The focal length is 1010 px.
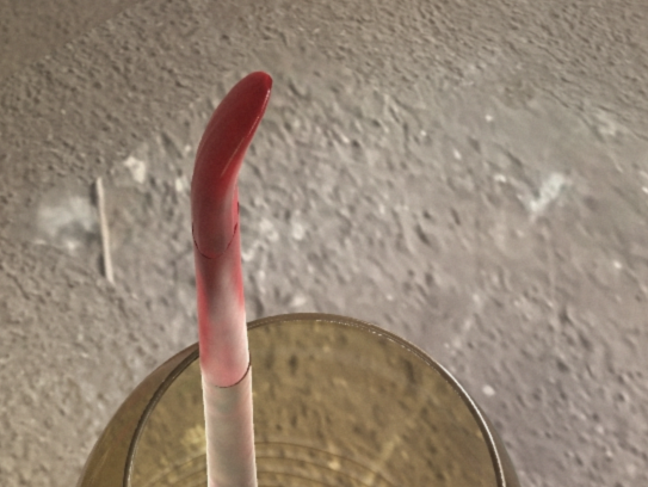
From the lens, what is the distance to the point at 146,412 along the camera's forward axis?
0.721ft

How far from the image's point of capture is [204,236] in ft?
0.581

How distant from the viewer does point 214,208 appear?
0.172 m

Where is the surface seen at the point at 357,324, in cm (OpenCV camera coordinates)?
(0.8, 1.9, 23.6)

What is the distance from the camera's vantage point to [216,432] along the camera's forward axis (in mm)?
230

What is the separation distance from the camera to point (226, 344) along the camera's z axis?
0.203 m

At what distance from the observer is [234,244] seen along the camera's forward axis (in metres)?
0.186

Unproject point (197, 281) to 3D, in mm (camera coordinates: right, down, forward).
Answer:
(-24, 7, 191)

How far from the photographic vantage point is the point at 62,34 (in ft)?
2.070

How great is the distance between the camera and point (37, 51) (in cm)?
61.9

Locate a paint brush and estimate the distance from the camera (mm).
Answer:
[209,196], 171 mm
